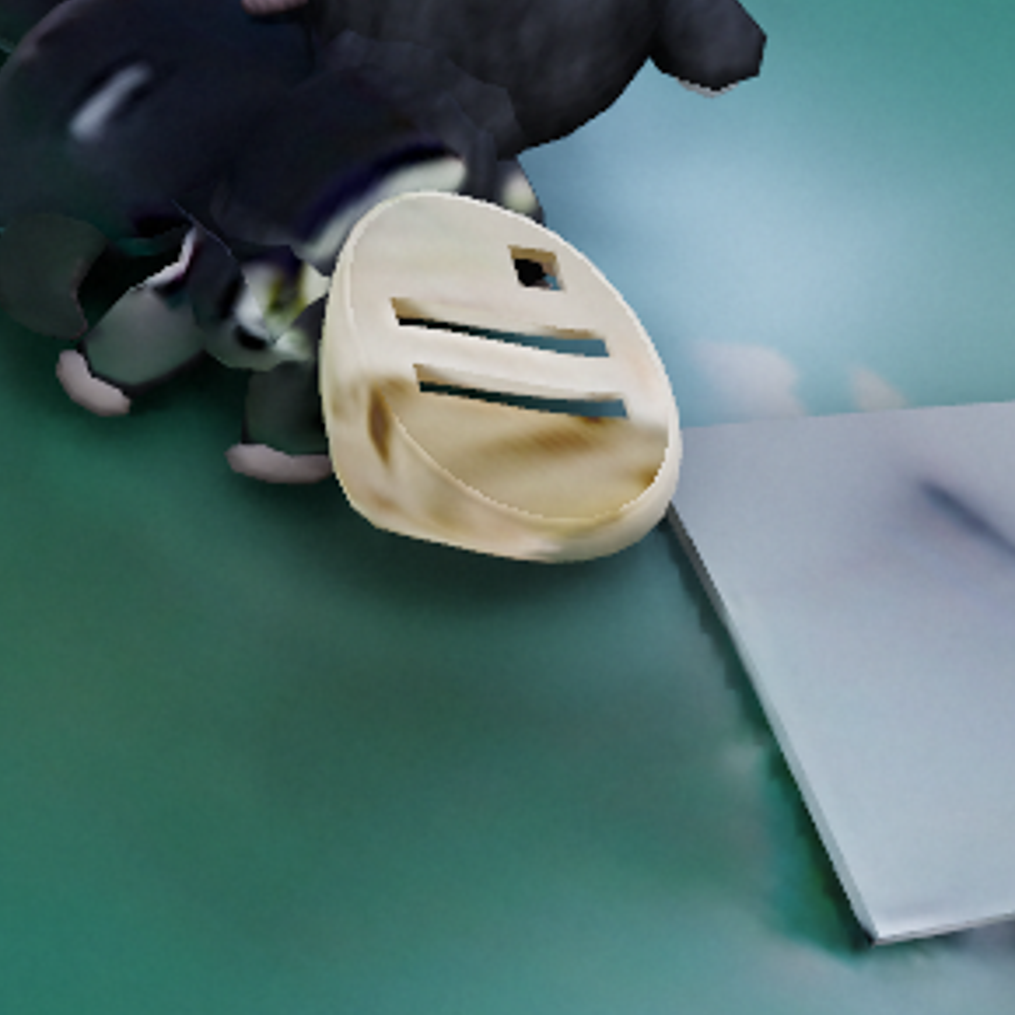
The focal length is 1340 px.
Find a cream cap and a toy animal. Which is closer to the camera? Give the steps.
Cream cap: at (439, 484), depth ≈ 18.8 cm
Toy animal: at (113, 40), depth ≈ 23.2 cm
Compare the depths: 18.8 < 23.2
Closer to the camera: cream cap
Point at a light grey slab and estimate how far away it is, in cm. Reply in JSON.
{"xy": [981, 740], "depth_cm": 19.6}
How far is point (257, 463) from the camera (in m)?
0.216
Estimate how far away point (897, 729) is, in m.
0.196
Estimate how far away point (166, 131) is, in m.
0.225
